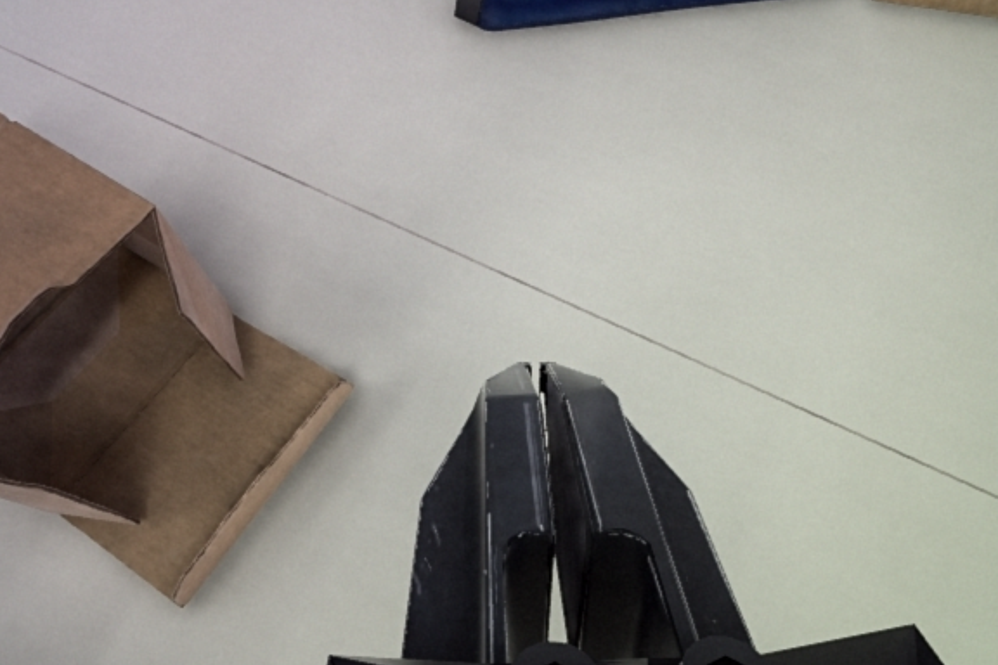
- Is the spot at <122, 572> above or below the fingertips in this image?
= below
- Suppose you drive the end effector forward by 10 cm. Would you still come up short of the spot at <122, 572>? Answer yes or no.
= no
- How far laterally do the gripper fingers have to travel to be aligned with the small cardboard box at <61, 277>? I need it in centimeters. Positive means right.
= -14.0
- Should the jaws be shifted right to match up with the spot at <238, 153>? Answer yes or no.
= no
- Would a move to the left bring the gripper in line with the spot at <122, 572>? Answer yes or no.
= yes
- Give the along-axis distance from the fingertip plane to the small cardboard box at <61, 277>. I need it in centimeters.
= 8.4
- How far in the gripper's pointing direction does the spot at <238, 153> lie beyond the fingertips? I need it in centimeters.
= 21.6
